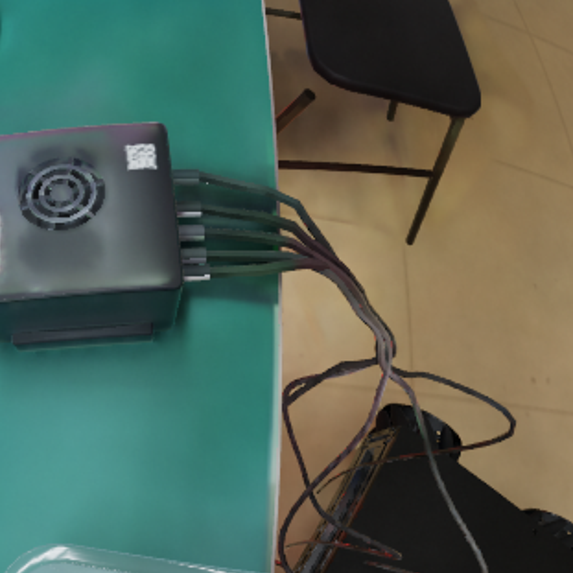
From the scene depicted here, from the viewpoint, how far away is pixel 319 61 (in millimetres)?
698

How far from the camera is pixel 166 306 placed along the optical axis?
20.2cm

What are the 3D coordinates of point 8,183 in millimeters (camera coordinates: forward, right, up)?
(188, -97, 42)

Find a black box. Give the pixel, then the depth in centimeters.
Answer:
(50,222), 18.6 centimeters

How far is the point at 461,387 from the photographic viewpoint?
1.335 ft

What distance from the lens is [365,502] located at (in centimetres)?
69.1

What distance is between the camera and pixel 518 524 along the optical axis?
74.4cm

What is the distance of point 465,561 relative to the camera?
2.301 feet

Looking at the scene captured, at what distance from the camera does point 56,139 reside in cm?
19.9

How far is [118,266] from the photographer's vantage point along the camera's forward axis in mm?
185

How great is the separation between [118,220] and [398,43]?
68.5 cm

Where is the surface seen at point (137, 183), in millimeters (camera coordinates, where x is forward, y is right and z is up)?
(199, -51, 39)
